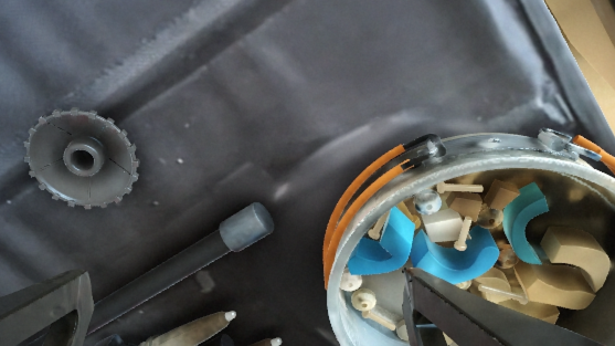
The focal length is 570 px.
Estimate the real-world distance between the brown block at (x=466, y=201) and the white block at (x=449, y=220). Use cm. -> 1.2 cm.
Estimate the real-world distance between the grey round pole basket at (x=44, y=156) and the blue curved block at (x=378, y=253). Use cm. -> 17.0 cm.
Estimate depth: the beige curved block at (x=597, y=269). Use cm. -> 28.6 cm.
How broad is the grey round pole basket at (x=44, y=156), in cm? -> 5.2 cm.
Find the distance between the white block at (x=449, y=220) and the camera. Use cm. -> 28.3 cm.
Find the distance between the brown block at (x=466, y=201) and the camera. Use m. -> 0.280 m.
